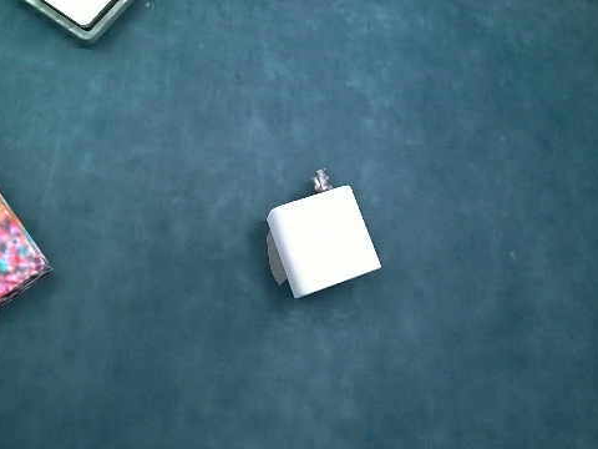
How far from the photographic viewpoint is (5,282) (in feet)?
0.793

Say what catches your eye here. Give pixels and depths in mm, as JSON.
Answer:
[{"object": "white power adapter", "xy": [304, 242], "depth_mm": 260}]

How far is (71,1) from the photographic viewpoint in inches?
10.98

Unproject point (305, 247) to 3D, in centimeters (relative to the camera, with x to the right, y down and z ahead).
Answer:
(0.4, 1.3, 26.0)

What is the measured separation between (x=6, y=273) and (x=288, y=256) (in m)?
0.147

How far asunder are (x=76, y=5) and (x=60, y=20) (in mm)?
16

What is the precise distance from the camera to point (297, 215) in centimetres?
26.3

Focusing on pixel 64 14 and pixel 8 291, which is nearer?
pixel 8 291

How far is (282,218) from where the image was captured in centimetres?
26.1

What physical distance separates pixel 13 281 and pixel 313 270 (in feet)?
0.513

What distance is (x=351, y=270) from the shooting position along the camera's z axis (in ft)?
0.857

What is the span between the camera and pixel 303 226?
0.859ft

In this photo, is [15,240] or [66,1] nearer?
[15,240]

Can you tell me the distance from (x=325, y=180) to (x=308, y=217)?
2.9cm

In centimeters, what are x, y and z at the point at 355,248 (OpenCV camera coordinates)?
(3.2, 1.4, 26.4)

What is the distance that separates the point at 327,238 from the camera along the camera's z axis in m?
0.263

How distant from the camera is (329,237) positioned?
0.263 m

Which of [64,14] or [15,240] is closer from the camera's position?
[15,240]
